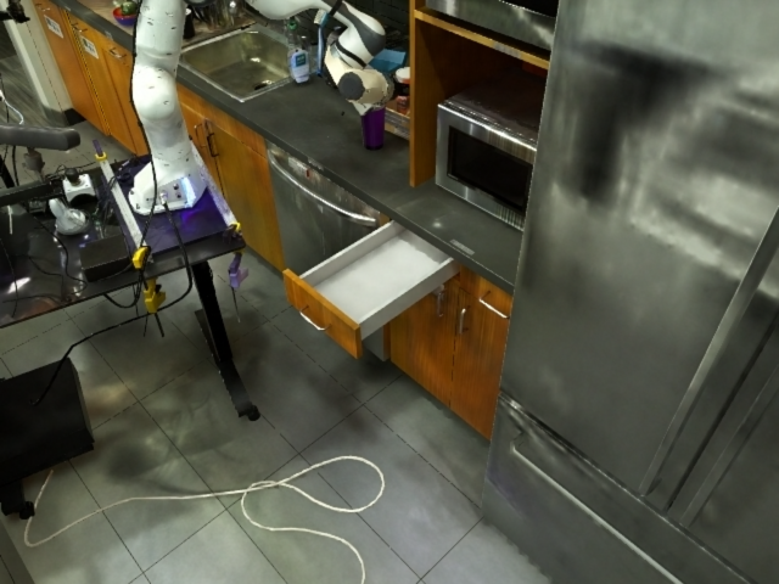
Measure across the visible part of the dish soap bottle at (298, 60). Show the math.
Real span ≈ 20.5 cm
Edges: (298, 28), (298, 86)
Span in pixels = 86 − 28 = 58 px
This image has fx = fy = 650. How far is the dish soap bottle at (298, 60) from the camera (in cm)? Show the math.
Distance = focal length × real span ÷ span in pixels = 650 × 20.5 ÷ 58 = 229.7 cm
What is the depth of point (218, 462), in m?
2.254
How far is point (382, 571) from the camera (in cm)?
197.6
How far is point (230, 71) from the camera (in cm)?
279.9
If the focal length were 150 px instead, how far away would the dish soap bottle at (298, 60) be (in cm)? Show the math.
Distance = focal length × real span ÷ span in pixels = 150 × 20.5 ÷ 58 = 53.0 cm
